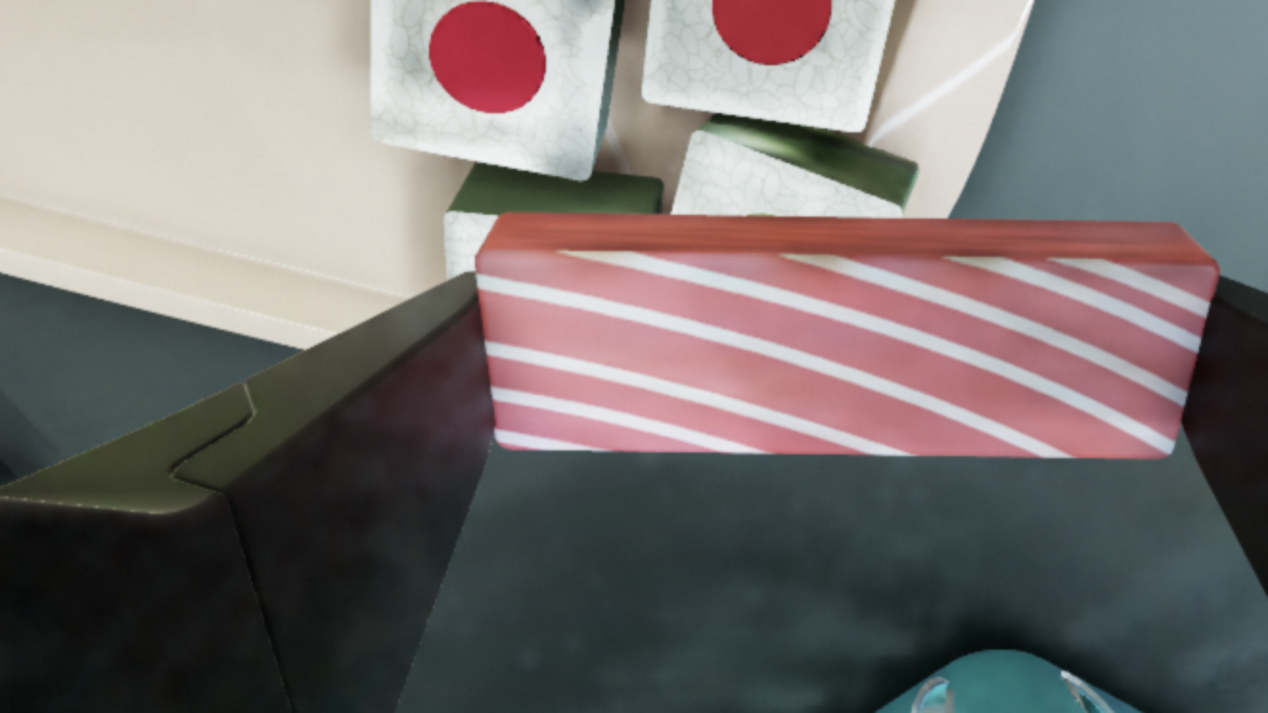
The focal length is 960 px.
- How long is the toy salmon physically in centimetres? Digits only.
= 7.5
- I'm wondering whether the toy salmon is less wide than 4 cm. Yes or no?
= yes
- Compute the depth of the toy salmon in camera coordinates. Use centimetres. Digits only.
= 10.0
